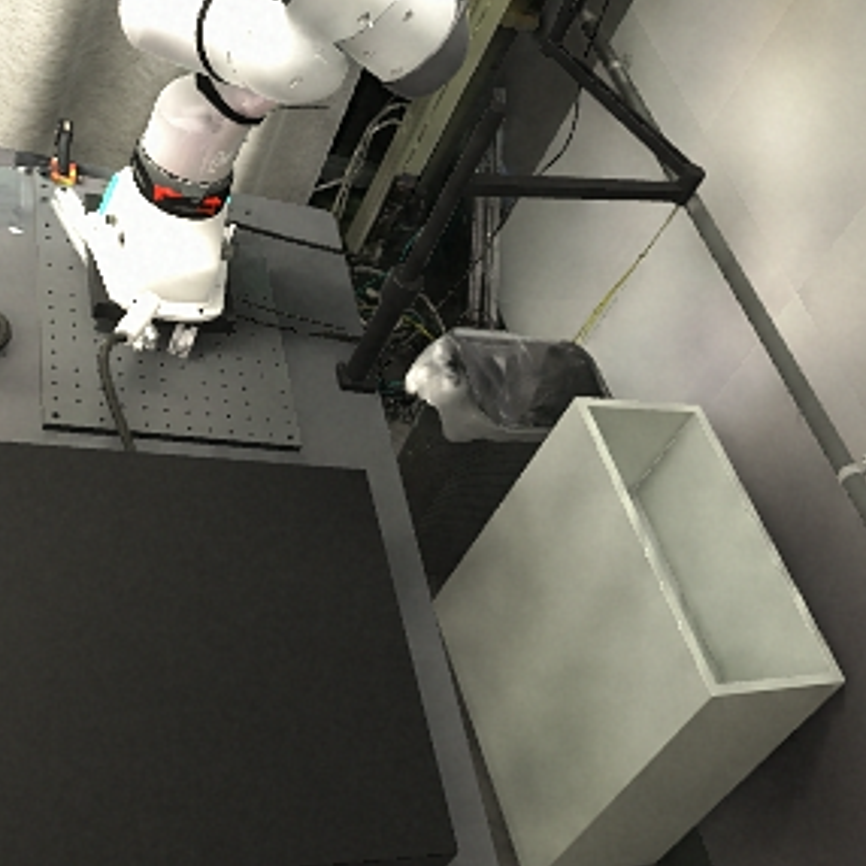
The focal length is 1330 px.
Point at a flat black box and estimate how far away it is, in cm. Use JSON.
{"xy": [158, 598], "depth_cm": 133.1}
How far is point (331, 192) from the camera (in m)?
3.662
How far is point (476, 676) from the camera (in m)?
2.651
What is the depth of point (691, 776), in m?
2.328
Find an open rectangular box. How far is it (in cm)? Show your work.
Position in the image: (594, 758)
Edges: (522, 472), (704, 816)
Span in the image = √((704 - 522)² + (816 - 472)²) = 389 px
True span ≈ 72.2 cm
Depth = focal length · true span / span in the image = 1330 · 72.2 / 389 = 246.9 cm
